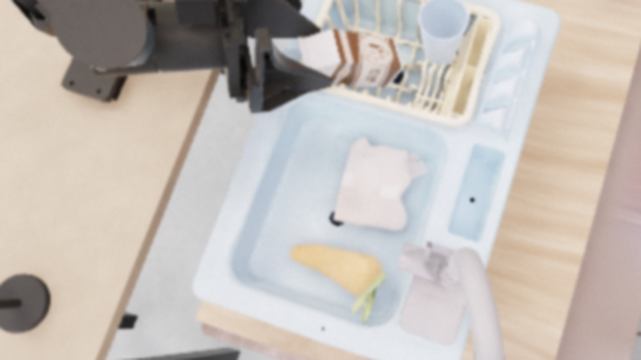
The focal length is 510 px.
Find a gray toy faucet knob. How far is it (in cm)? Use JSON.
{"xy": [418, 256], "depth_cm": 43.0}
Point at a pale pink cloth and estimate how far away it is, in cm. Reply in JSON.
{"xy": [384, 181], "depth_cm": 54.1}
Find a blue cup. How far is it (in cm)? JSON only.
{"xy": [448, 30], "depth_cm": 53.8}
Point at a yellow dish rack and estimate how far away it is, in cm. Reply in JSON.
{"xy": [472, 53], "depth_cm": 55.6}
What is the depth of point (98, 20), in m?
0.334
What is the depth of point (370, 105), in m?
0.516
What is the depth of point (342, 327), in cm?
47.5
